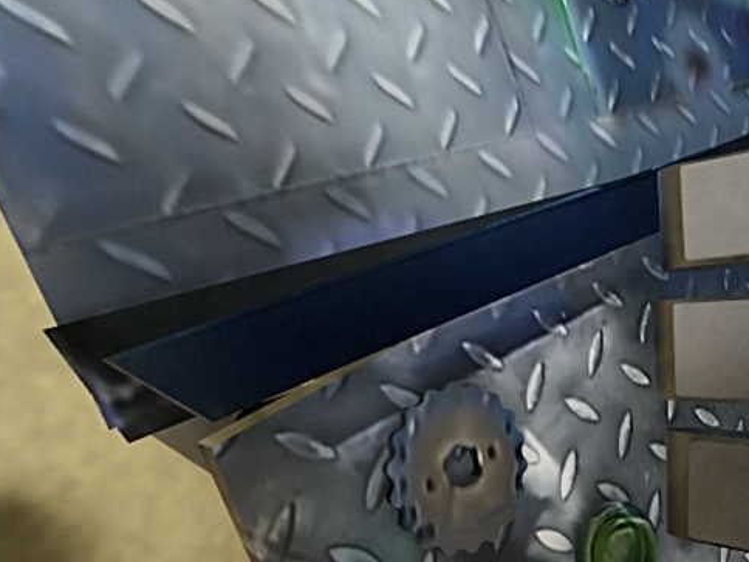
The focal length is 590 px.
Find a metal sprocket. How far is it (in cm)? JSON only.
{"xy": [427, 493], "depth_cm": 25.0}
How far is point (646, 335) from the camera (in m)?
0.342
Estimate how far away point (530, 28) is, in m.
0.322
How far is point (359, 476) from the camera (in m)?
0.241
